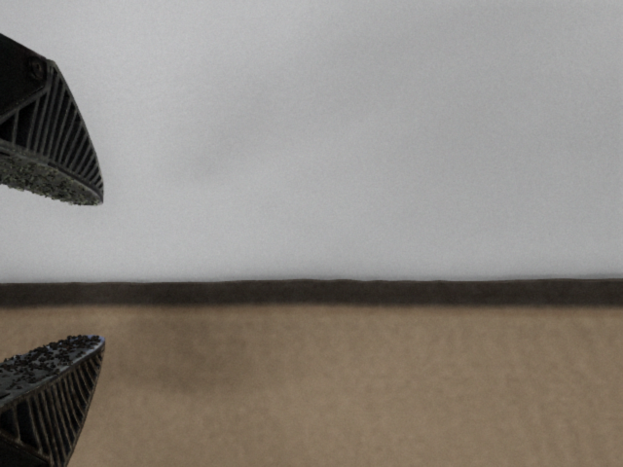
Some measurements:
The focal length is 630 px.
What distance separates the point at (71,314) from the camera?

Roughly 21.3 cm.

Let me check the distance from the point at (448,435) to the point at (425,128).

Roughly 10.3 cm.

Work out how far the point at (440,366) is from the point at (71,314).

Roughly 12.3 cm.

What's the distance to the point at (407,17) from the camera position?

Roughly 23.5 cm.

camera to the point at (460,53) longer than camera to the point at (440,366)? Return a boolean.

True

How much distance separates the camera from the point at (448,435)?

Roughly 18.8 cm.

